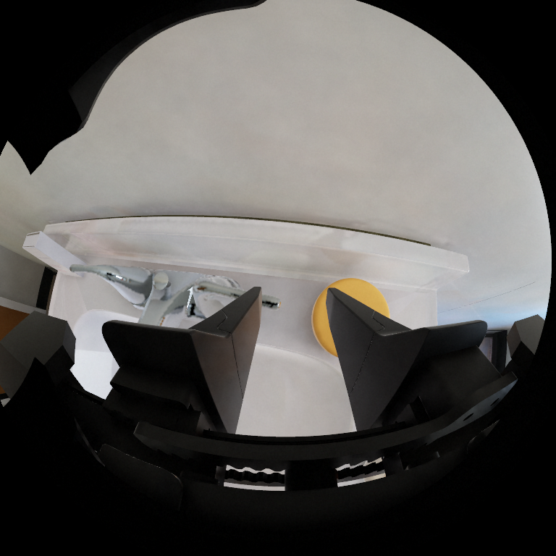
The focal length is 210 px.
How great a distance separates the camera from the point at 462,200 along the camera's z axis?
0.103 meters

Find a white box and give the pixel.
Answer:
(56,253)

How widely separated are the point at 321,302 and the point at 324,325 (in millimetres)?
20

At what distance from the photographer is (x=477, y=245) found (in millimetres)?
146

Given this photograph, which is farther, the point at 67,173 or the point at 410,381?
the point at 67,173

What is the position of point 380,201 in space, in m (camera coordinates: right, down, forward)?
(0.075, -0.056, 0.133)

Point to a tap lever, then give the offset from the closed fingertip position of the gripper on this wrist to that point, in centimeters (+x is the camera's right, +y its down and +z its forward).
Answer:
(125, 276), offset (-15.8, -1.1, 5.5)

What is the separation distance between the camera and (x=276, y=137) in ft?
0.314

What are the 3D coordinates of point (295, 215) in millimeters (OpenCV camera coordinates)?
(14, -52, 170)

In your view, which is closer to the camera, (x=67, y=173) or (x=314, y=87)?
(x=314, y=87)

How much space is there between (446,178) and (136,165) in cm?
21.5

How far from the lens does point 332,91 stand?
0.211ft

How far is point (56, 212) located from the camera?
0.169m

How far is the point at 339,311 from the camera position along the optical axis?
9.0 cm

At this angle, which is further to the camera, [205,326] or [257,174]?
[257,174]

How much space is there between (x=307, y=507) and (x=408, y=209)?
0.173m

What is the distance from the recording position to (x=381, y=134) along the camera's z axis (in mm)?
80

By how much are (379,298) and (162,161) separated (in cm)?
20.7

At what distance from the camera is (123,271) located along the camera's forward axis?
6.54 inches
